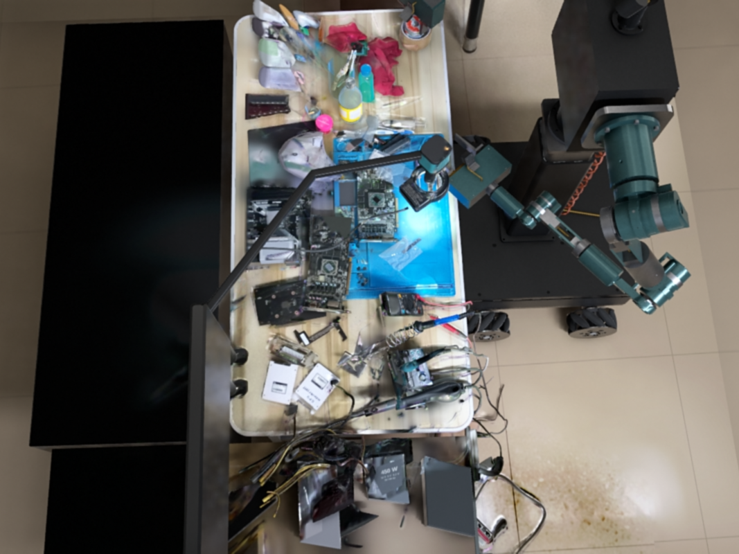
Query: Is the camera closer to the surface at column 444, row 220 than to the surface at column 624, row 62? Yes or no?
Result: no
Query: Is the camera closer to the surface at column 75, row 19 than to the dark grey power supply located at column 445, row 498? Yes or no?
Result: no
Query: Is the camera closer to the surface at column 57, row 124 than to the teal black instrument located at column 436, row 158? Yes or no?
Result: no
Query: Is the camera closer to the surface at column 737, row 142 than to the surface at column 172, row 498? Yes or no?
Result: no
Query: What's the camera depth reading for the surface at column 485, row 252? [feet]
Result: Maybe 8.6 feet.
